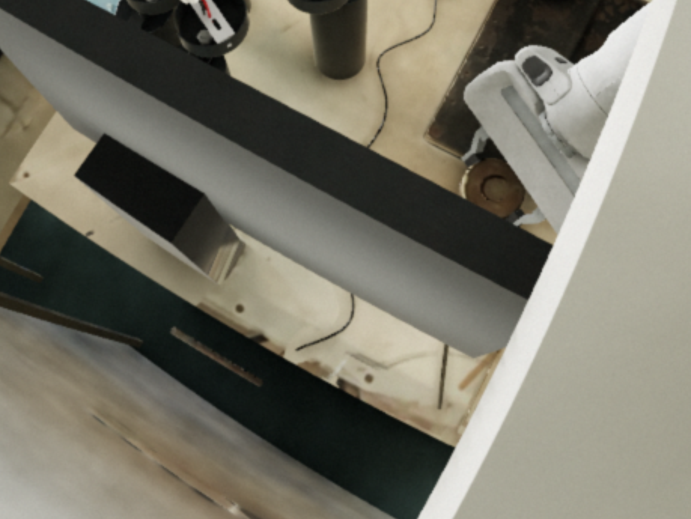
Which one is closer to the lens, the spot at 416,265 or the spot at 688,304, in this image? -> spot at 688,304
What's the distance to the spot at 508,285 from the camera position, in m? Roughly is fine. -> 0.31
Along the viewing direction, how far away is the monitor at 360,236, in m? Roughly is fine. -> 0.37
